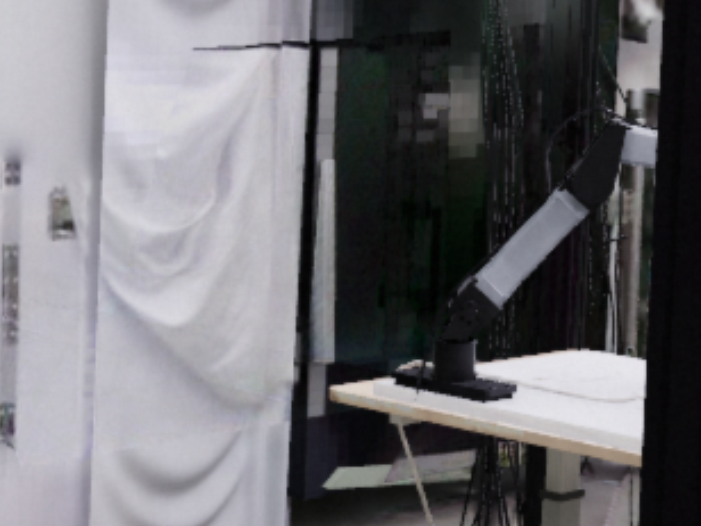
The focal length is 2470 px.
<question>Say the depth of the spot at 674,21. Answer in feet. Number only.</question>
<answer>6.3</answer>
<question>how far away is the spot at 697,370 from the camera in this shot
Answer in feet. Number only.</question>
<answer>6.3</answer>
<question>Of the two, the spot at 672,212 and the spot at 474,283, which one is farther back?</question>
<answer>spot at 474,283</answer>
